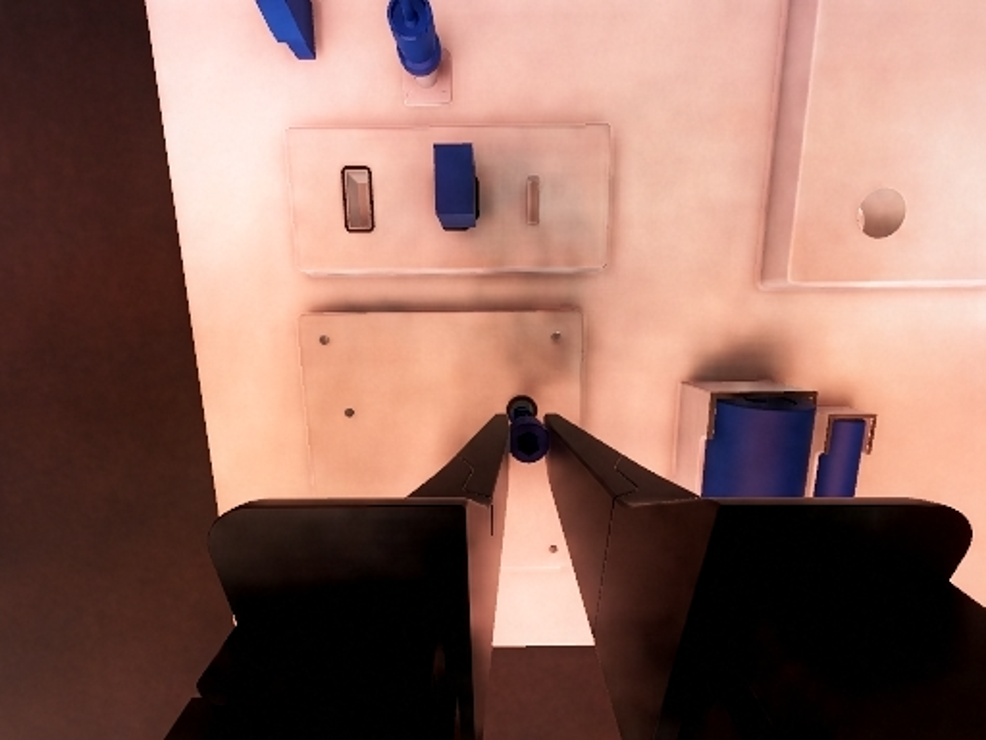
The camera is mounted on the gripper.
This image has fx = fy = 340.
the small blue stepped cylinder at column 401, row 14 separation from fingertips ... 13.1 centimeters
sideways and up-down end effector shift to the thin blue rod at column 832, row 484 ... Right 12.6 centimeters / down 3.3 centimeters
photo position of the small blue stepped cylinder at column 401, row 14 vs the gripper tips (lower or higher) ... Higher
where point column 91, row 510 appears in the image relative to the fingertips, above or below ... Below
